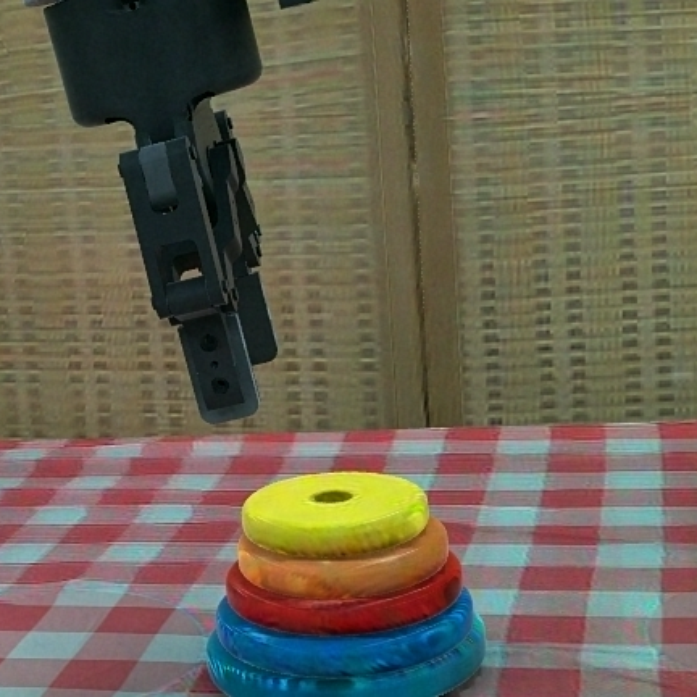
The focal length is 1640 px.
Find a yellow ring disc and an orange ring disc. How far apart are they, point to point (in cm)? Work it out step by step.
Yellow ring disc: pixel (300, 520), depth ~ 65.9 cm
Orange ring disc: pixel (318, 580), depth ~ 64.7 cm
Gap across the image ~ 2.3 cm
Depth gap = 65.9 - 64.7 = 1.2 cm
Straight-line distance = sqrt(gap across the image**2 + depth gap**2) = sqrt(2.3**2 + 1.2**2) = 2.6 cm
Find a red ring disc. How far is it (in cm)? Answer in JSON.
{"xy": [255, 612], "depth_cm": 66.2}
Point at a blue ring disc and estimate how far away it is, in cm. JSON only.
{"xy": [267, 651], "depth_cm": 65.3}
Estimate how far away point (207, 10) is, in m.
0.59
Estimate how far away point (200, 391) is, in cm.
59.7
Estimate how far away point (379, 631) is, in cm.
64.7
